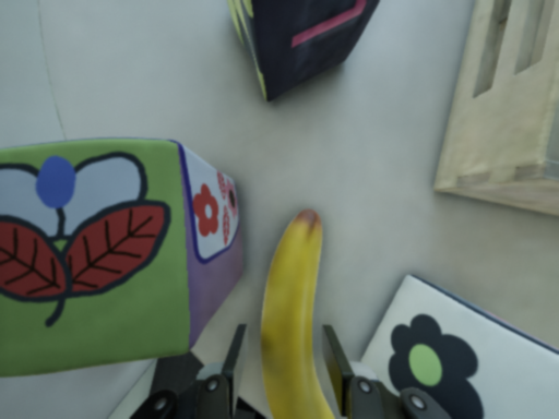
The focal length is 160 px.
Q1. Sideways move to line up with point 439,187, please.
[1] 12 centimeters left [2] 12 centimeters right
A1. [2]

Q2. What is the up/down distance the TCP must travel in the tool frame to align with point 439,187?
[1] 11 centimeters down [2] 11 centimeters up
A2. [2]

Q3. In the gripper's own coordinates, how far up or down is point 191,63 from its approach axis?
[1] 21 centimeters down [2] 21 centimeters up
A3. [2]

Q4. how far r the fingers from point 445,13
[1] 46 centimeters [2] 28 centimeters [3] 77 centimeters [4] 17 centimeters
A4. [2]

Q5. tcp to point 439,187 along the approach axis, how far
A rough figure will do.
A5. 1 centimeter

Q6. sideways offset point 191,63 vs gripper
[1] 8 centimeters left [2] 8 centimeters right
A6. [1]

